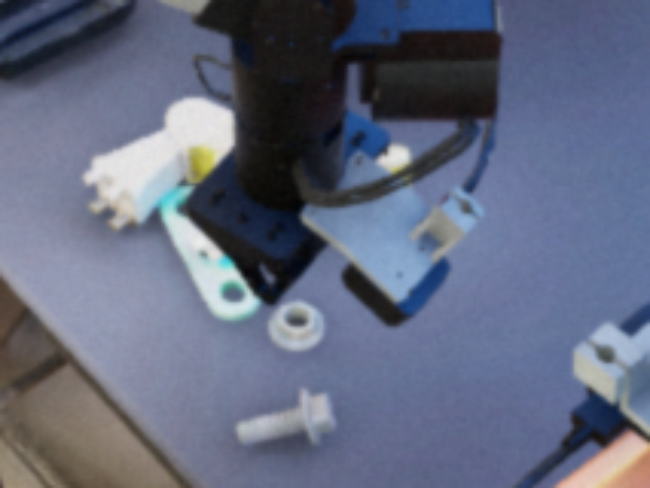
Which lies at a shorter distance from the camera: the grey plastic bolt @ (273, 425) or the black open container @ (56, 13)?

The grey plastic bolt

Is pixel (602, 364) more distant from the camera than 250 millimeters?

Yes

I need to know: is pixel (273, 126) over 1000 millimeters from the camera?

No

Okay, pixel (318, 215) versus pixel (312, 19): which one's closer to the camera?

Pixel (312, 19)

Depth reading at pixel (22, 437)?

1769 millimeters

